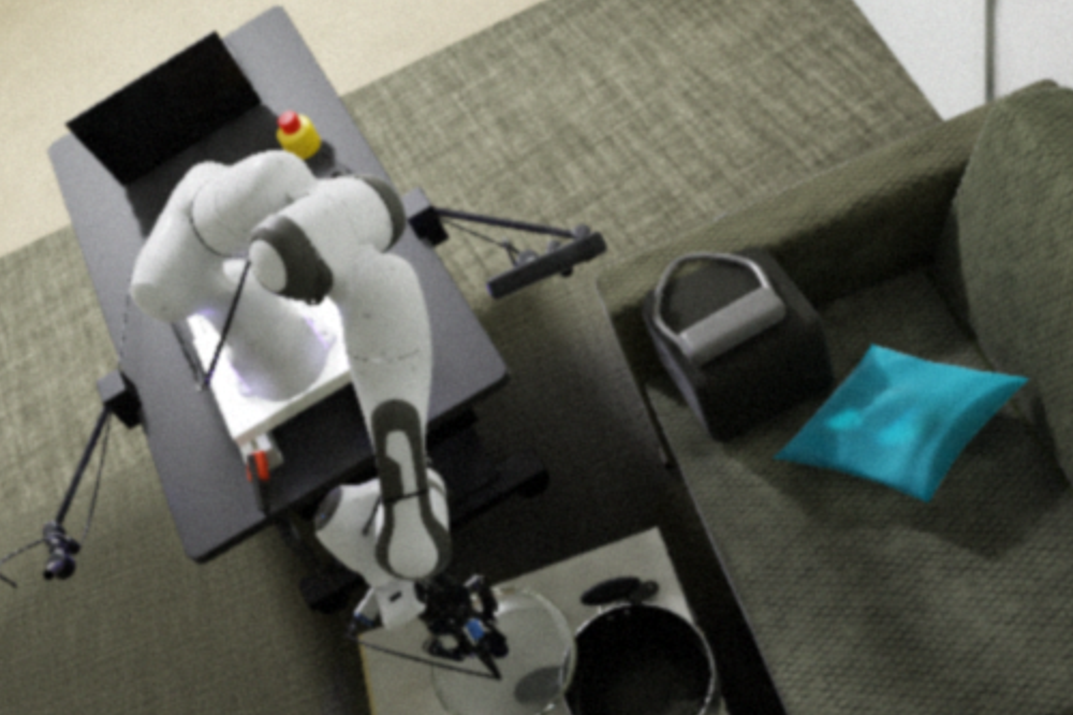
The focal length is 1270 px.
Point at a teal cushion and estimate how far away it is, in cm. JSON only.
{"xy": [895, 398], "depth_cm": 195.9}
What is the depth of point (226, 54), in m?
2.464
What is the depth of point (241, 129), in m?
2.603
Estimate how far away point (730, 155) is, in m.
3.026
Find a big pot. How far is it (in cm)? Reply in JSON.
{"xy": [655, 658], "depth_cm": 198.0}
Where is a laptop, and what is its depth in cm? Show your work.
Location: (204, 71)
Edge pixels: (94, 154), (240, 64)
Size in the image = sqrt((240 - 94)^2 + (154 - 64)^2) = 172 px
True size ≈ 34.0 cm
Depth = focal length * true size / size in the image = 1270 * 34.0 / 172 = 251.0 cm
